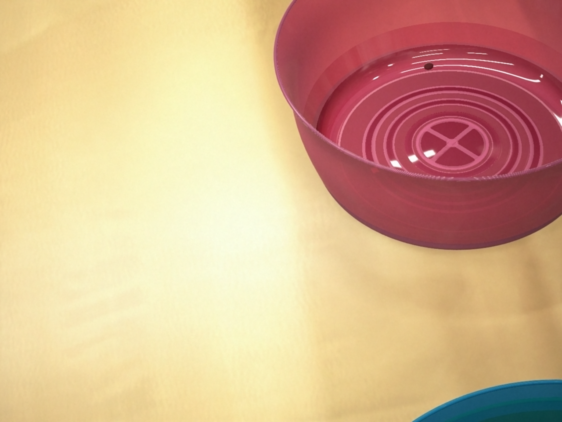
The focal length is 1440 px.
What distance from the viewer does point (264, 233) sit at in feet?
1.57

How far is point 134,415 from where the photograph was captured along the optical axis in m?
0.43

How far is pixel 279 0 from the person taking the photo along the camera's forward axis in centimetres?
56.1

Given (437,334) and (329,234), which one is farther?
(329,234)

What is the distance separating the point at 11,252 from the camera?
48.0 cm

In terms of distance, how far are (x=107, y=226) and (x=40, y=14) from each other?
0.388 feet

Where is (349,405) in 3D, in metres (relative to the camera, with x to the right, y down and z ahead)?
(0.020, 0.058, 0.432)

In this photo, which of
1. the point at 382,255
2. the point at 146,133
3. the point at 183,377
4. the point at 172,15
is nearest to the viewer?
the point at 183,377

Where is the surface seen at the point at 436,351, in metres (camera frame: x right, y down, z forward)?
(0.048, 0.043, 0.444)

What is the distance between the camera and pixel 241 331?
453mm

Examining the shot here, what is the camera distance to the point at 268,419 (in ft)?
1.41

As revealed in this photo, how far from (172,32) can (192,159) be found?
0.07m

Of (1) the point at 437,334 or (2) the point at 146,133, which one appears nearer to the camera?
(1) the point at 437,334

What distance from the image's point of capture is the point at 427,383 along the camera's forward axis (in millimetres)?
436

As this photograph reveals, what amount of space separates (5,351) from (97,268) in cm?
4.2

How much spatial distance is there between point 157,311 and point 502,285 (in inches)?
4.35

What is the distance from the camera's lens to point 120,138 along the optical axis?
20.24 inches

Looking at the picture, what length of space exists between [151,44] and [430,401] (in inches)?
7.57

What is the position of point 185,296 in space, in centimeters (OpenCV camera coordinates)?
(-3.1, 2.8, 46.3)

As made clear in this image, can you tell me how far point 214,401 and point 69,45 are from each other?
177 millimetres

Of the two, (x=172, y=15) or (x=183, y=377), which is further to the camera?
(x=172, y=15)

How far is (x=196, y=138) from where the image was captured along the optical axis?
20.16 inches

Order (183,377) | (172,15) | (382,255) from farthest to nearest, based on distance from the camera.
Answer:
(172,15), (382,255), (183,377)
